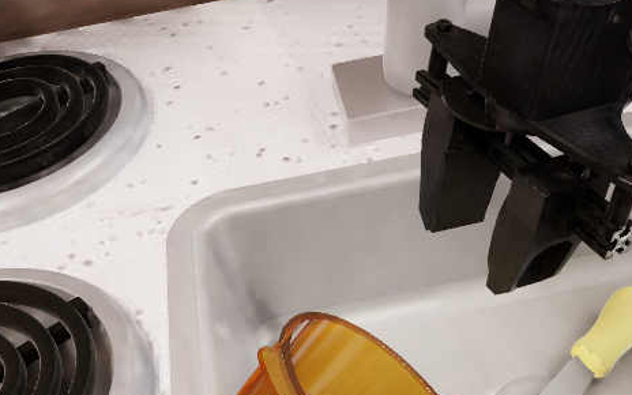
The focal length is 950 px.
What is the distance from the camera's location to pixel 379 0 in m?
0.512

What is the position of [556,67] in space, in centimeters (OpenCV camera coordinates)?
(6.9, -3.7, 27.1)

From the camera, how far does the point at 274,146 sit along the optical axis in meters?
0.420

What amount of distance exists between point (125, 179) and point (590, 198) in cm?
21.2

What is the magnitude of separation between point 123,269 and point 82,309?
1.57 inches

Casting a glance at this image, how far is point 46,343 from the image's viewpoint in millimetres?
317

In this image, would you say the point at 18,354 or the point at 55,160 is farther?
the point at 55,160

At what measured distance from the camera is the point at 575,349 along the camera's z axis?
14.83 inches

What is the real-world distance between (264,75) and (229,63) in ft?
0.080

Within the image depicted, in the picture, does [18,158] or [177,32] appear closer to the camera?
[18,158]

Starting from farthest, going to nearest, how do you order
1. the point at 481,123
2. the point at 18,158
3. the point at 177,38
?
the point at 177,38 > the point at 18,158 > the point at 481,123

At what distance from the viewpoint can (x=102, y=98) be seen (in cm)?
43.8

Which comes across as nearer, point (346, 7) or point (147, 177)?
point (147, 177)

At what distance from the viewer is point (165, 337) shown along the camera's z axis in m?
0.339

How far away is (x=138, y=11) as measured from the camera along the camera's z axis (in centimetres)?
53.3

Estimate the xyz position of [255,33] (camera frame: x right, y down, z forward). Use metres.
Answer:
(-0.032, -0.086, 0.502)

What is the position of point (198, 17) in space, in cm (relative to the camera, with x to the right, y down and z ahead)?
(-6.4, -9.9, 52.5)

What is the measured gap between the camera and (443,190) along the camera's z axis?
1.058 ft

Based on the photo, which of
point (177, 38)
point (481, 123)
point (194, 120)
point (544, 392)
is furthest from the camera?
point (177, 38)

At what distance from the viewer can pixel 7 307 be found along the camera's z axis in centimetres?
33.4

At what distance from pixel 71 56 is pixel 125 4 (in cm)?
7.2

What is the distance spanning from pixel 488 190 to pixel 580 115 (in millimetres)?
57
